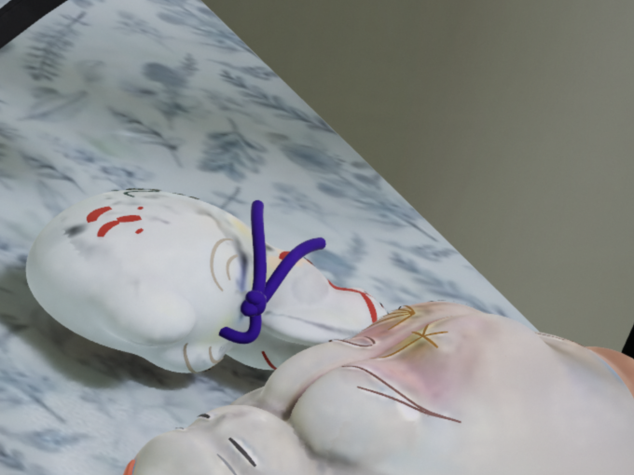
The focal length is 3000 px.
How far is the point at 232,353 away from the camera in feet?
3.616

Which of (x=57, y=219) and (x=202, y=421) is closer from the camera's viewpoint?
(x=202, y=421)

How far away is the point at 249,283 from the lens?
1083mm

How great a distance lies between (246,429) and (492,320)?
0.100 meters

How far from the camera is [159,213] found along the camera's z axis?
1.084 meters

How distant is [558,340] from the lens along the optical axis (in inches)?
41.38

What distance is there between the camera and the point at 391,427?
0.966 m

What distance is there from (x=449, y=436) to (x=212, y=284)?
13.3 centimetres

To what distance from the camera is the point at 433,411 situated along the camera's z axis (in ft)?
3.205

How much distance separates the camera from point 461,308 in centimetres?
103.5

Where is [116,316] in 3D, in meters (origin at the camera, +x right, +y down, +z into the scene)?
(-0.070, 0.027, 1.047)

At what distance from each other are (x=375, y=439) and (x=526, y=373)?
6.9 cm

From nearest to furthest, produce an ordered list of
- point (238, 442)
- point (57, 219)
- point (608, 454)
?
point (238, 442) < point (608, 454) < point (57, 219)

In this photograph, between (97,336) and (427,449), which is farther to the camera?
(97,336)

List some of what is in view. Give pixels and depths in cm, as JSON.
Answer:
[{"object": "white figurine", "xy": [143, 251], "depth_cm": 106.5}]

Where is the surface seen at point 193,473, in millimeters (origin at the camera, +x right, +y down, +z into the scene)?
(-39, 75, 948)

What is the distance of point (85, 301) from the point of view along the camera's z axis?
106.1 centimetres

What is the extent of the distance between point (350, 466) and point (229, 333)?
4.92 inches
